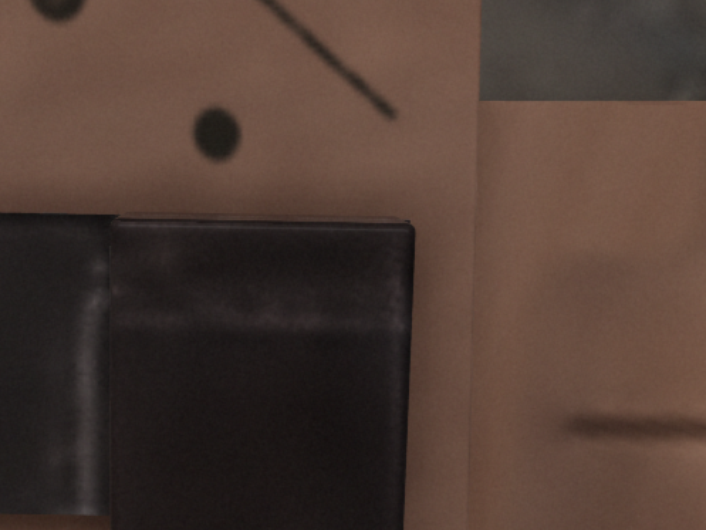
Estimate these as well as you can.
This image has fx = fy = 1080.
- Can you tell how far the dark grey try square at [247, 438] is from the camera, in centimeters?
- Looks like 12.2 centimeters.
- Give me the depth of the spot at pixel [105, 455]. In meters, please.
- That's 0.126 meters.
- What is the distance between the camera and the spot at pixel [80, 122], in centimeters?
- Around 13.8 centimeters.
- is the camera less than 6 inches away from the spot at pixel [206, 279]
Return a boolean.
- true
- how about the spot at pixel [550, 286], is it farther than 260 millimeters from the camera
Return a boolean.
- false
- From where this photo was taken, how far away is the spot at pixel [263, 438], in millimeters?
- Close to 122 millimeters.
